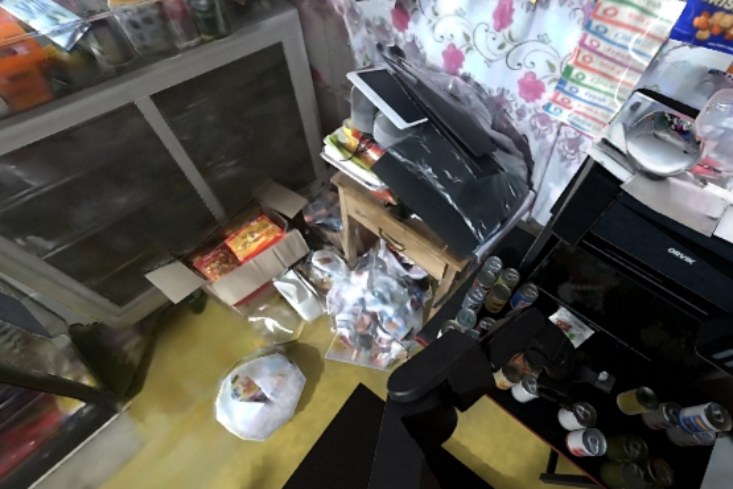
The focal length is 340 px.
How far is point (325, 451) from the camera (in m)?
1.39
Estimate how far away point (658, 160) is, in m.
0.49
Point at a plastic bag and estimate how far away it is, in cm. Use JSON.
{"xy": [387, 312], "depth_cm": 151.5}
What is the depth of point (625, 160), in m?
0.52
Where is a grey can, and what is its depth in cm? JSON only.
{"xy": [572, 420], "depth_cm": 78.9}
